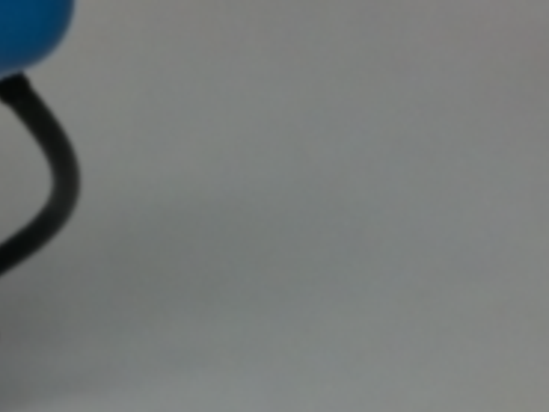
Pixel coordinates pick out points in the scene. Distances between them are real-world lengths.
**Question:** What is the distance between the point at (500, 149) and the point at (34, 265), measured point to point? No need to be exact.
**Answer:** 24 cm

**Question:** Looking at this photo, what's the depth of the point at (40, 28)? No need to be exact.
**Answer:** 112 cm

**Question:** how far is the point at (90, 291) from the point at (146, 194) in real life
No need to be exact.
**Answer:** 6 cm

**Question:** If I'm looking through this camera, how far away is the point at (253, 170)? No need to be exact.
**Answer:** 156 cm

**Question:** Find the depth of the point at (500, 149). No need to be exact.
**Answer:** 161 cm

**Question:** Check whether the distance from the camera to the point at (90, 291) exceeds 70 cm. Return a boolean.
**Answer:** true

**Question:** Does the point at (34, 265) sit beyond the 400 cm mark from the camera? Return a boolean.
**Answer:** false

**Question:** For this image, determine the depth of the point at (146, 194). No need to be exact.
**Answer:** 154 cm

